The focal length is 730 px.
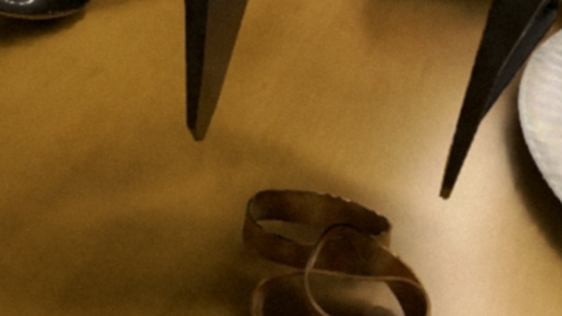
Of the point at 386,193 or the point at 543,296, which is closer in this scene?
the point at 543,296

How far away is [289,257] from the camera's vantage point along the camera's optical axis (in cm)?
23.8

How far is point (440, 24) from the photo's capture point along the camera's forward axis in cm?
36.5

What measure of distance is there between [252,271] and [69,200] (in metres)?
0.073

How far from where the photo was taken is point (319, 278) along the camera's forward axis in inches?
9.58

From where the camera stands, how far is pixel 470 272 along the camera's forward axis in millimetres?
246

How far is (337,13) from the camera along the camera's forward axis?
36.9 cm

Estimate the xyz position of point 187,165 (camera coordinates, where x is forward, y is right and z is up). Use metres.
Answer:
(0.283, -0.035, -0.003)

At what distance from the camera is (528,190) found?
27.6cm

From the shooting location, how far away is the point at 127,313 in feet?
0.763

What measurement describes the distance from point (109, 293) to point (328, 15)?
0.624 ft

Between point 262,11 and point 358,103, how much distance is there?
0.086m

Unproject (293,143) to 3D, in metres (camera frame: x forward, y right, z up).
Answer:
(0.294, 0.005, 0.006)

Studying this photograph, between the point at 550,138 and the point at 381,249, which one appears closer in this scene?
the point at 381,249

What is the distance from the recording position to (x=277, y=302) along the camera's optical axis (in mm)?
236

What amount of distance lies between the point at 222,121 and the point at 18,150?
0.255ft
